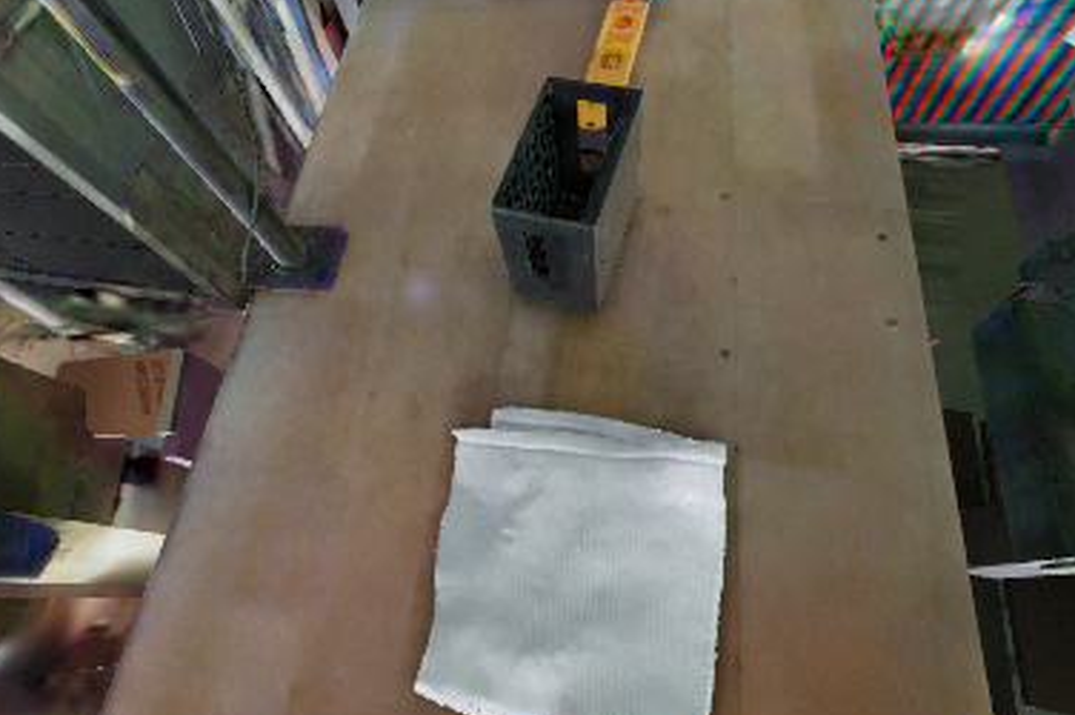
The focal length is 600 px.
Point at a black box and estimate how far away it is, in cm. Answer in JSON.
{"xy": [533, 221], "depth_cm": 42.4}
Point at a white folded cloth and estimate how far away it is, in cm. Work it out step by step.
Pixel: (607, 561)
Edges: (434, 573), (717, 614)
Size in the image = sqrt((717 - 434)**2 + (614 - 573)**2) = 286 px
True size ~ 19.5 cm
Distance = focal length * true size / size in the image = 600 * 19.5 / 286 = 40.9 cm
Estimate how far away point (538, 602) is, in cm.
41.6
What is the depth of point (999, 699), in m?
0.926
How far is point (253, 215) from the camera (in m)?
0.518
